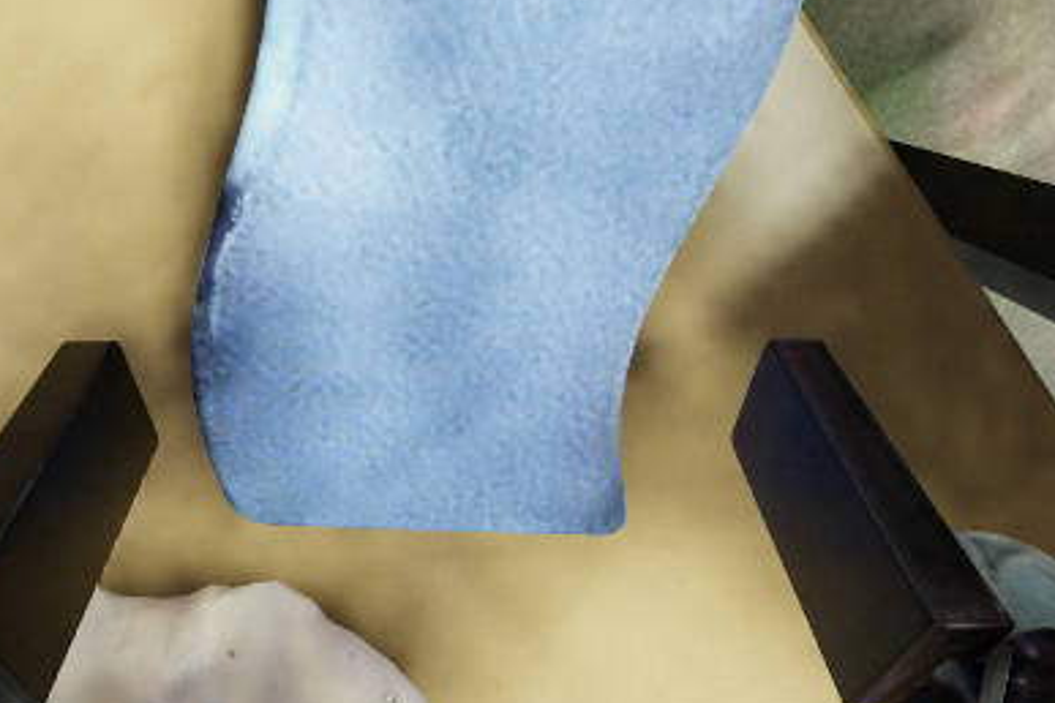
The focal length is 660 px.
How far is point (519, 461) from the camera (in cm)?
9.7
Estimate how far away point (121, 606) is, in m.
0.125
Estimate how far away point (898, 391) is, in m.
0.117
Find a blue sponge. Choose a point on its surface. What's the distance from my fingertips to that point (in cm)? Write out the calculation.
Where the fingertips would meet: pixel (446, 324), depth ≈ 10.3 cm
Blue sponge: pixel (459, 145), depth ≈ 8.0 cm
Ahead = object depth − fingertip depth = 8.0 − 10.3 = -2.3 cm
Right of the fingertips ≈ 0.2 cm
Down from the fingertips ≈ -2.4 cm
Distance = √(ahead² + right² + down²) = √((-2.3)² + 0.2² + (-2.4)²) = 3.3 cm
